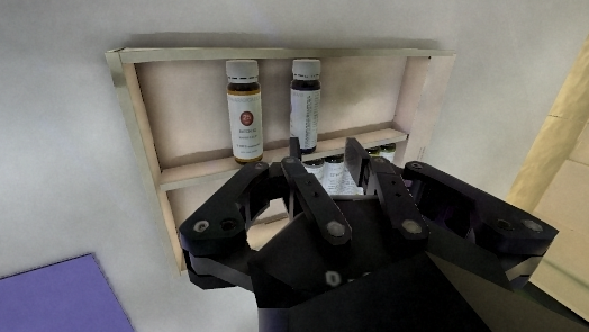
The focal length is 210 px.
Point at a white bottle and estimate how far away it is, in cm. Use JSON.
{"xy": [243, 102], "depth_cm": 14.8}
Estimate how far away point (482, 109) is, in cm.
32.4
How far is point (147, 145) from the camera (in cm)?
14.0
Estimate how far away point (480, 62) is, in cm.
27.8
